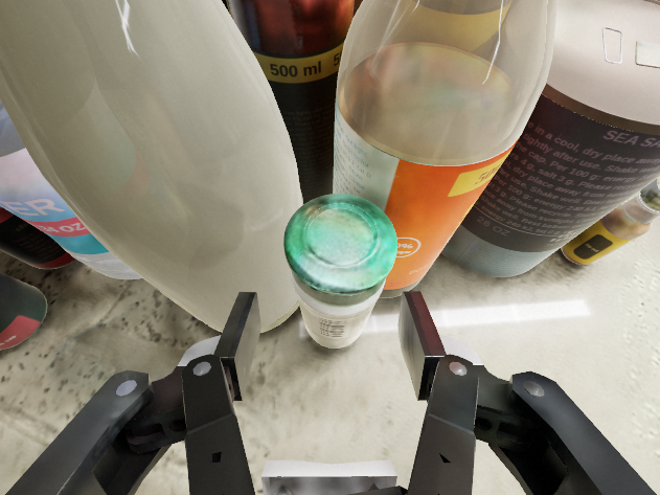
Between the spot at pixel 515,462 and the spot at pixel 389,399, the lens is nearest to the spot at pixel 515,462.
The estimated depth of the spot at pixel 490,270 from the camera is 0.22 m.
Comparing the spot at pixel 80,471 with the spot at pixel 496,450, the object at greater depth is the spot at pixel 496,450.
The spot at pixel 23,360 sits 0.20 m from the camera.
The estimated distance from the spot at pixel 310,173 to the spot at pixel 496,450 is 0.17 m.
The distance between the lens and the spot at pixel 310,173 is 0.21 m.
